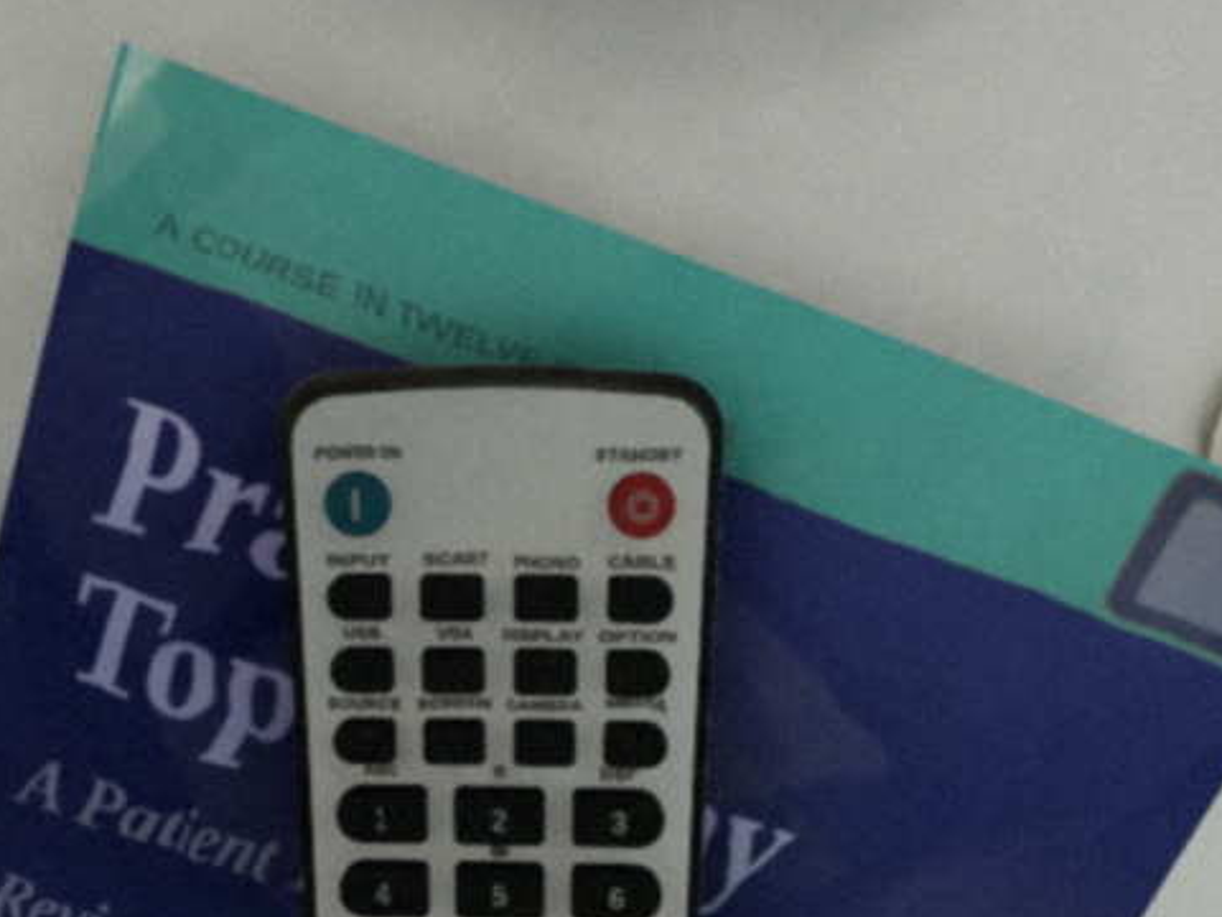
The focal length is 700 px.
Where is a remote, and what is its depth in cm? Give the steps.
Position in the image: (520, 617)
Edge pixels: (305, 910), (700, 910)
Apparent span = 700 - 305 = 395 px
Physical span ~ 4.8 cm
Distance from the camera = focal length * physical span / apparent span = 700 * 4.8 / 395 = 8.5 cm
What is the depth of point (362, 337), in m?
0.09
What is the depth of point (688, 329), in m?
0.09
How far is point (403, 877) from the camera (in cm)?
8.4
